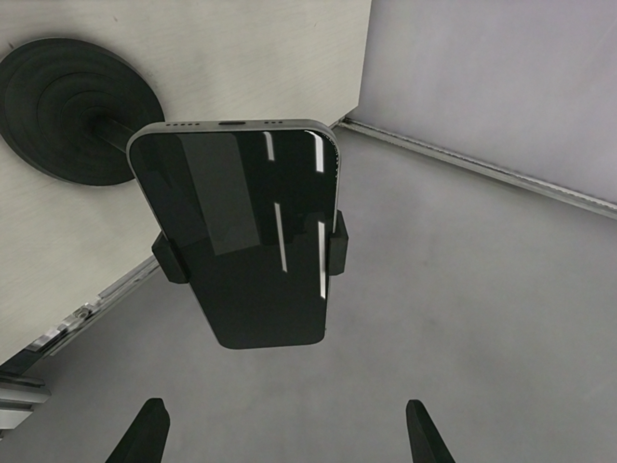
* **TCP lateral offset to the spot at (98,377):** 26 cm left
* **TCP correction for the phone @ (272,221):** 1 cm left, then 7 cm up
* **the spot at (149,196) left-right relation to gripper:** Left
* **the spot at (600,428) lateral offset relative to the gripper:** 33 cm right
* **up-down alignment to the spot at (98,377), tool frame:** 18 cm down
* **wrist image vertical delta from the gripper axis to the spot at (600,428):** 19 cm down
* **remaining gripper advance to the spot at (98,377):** 16 cm
